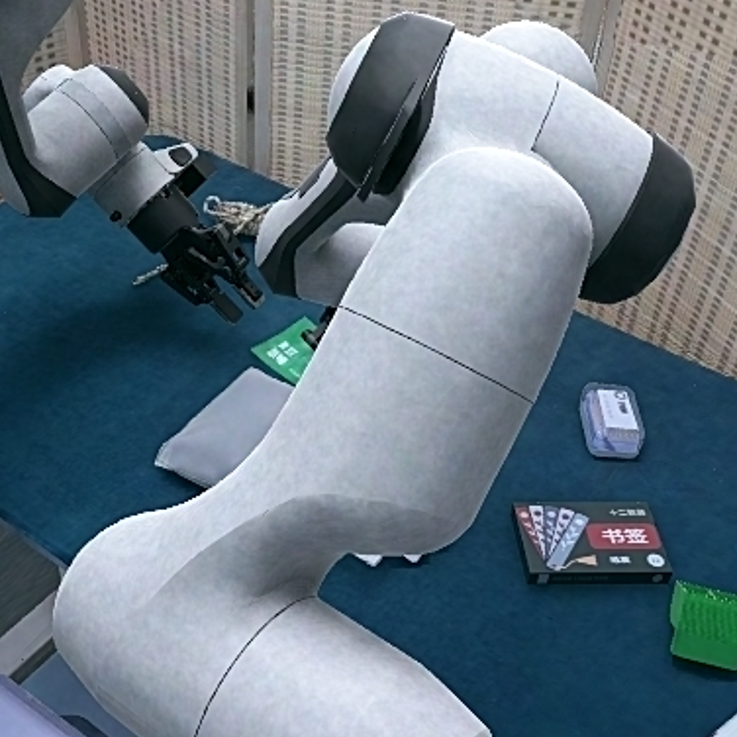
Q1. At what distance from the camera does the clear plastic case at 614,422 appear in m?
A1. Depth: 1.191 m.

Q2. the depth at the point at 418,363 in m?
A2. About 0.485 m from the camera.

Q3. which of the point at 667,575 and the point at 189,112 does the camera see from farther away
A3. The point at 189,112, by depth.

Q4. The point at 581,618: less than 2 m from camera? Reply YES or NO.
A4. YES

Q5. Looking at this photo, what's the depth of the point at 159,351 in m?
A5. I'd estimate 1.285 m.

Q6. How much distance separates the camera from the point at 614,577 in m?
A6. The camera is 1.048 m from the point at 614,577.

